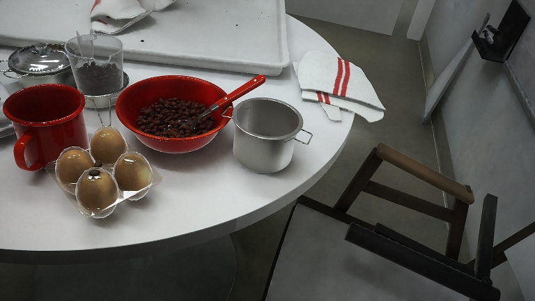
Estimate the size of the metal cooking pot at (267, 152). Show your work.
Actual span: about 11.1 cm
Opposite edges: (253, 98), (283, 168)
Span in pixels = sqrt((283 - 253)^2 + (168 - 98)^2) = 76 px
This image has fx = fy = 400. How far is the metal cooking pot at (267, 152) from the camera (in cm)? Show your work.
Distance from the camera = focal length * actual span / span in pixels = 400 * 11.1 / 76 = 58.4 cm
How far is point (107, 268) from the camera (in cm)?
119.4
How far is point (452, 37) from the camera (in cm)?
211.3
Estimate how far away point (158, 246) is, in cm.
47.0
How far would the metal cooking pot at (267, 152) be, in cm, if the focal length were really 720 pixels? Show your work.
Distance from the camera = focal length * actual span / span in pixels = 720 * 11.1 / 76 = 105.2 cm
